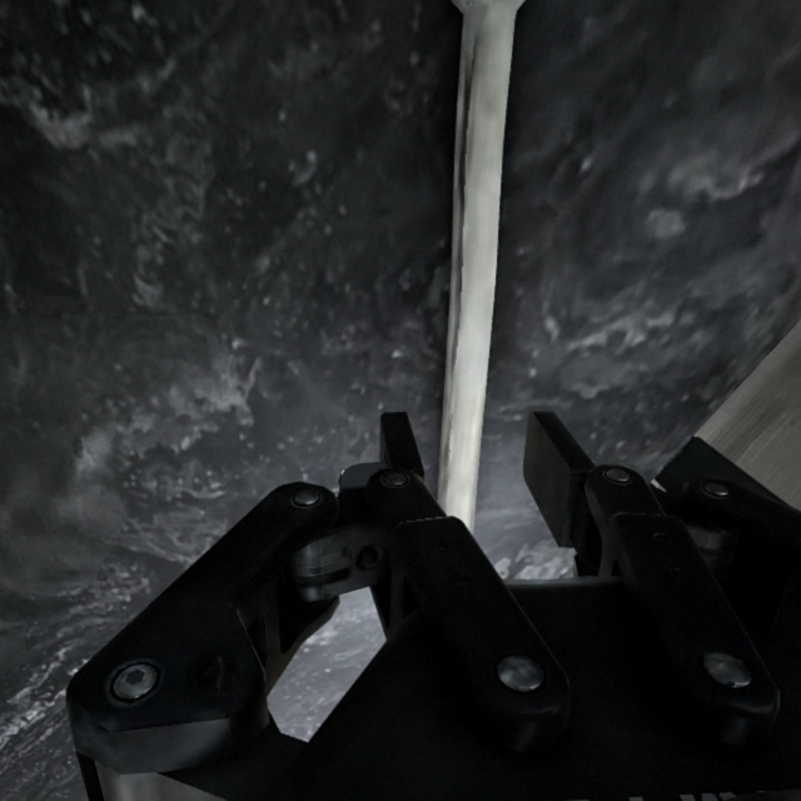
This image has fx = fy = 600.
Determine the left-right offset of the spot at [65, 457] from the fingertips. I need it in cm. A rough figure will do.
13 to the left
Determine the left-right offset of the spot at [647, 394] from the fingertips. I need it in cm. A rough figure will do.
7 to the right
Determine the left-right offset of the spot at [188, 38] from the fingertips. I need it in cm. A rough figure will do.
7 to the left
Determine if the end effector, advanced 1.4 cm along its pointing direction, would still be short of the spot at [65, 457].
Yes.
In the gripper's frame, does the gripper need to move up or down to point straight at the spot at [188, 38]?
up
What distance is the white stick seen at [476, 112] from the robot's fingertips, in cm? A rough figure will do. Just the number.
9
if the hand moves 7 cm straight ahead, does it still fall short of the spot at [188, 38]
No.
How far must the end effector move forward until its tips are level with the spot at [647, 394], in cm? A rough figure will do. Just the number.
3
